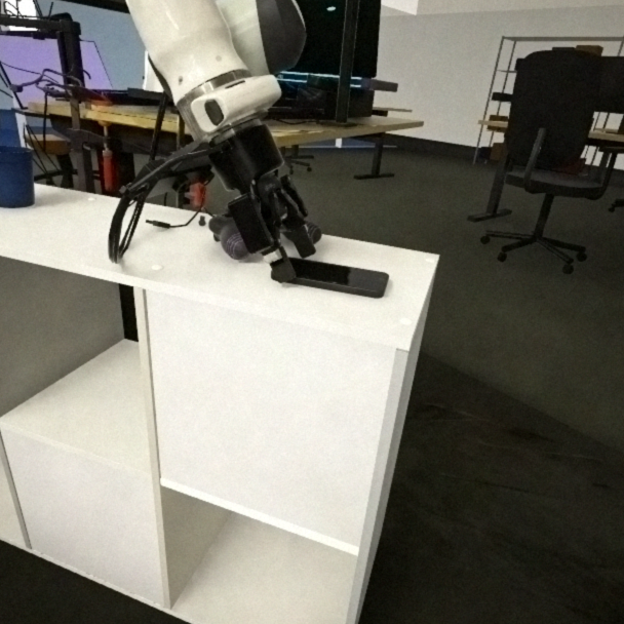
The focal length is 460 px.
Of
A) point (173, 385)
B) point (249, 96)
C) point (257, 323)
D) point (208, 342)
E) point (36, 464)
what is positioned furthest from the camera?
point (36, 464)

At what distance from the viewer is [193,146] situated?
501 mm

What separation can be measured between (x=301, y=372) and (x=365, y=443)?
10.7 cm

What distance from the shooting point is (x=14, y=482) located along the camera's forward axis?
0.78 metres

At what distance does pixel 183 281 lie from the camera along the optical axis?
0.52 meters

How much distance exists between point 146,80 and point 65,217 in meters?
0.49

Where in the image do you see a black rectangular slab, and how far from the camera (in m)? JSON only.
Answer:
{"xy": [315, 271], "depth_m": 0.555}

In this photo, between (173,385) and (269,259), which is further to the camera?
(173,385)

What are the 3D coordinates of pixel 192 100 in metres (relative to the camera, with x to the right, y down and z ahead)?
(-0.122, -0.215, 0.471)

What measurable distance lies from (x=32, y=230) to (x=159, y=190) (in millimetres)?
261

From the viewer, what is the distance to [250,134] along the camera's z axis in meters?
0.49

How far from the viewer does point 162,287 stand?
1.679 feet

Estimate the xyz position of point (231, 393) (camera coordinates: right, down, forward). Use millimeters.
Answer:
(-94, 96, 540)

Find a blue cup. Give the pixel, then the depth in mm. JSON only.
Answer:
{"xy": [2, 168], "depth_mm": 692}

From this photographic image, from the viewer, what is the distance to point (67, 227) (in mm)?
663

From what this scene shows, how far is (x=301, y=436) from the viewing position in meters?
0.53

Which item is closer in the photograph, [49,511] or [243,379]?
[243,379]

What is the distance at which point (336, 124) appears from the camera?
44.85 inches

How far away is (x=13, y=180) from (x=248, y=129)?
1.461 feet
